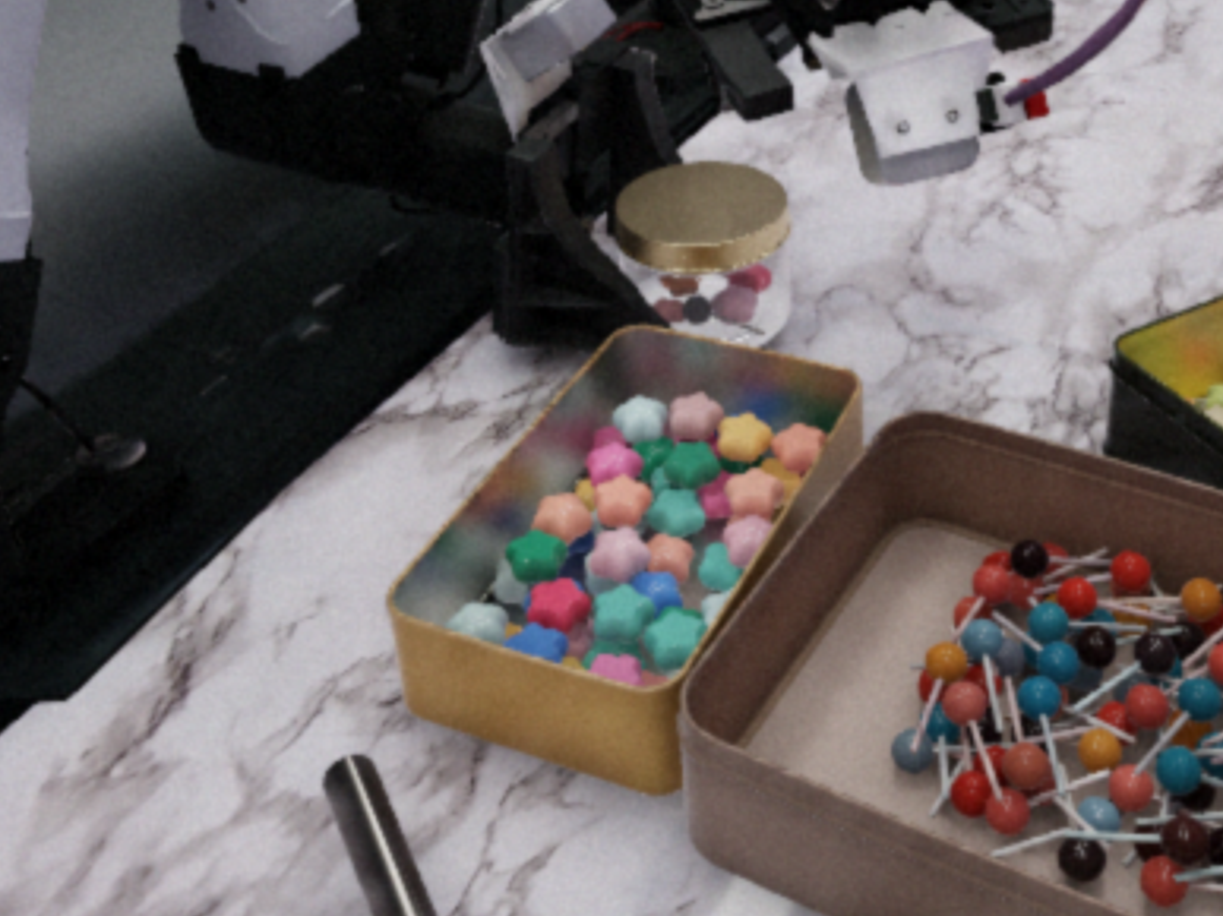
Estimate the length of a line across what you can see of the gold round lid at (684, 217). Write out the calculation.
Actual span: about 8.0 cm
Edge pixels: (617, 217), (789, 217)
Span in the image = 789 - 617 = 172 px
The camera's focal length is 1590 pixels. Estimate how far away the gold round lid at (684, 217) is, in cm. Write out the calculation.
Distance = focal length * actual span / span in the image = 1590 * 8.0 / 172 = 74.0 cm
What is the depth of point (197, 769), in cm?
55.4
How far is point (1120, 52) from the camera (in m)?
1.033
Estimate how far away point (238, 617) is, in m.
0.618
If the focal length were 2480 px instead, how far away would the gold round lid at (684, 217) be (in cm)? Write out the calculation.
Distance = focal length * actual span / span in the image = 2480 * 8.0 / 172 = 115.3 cm
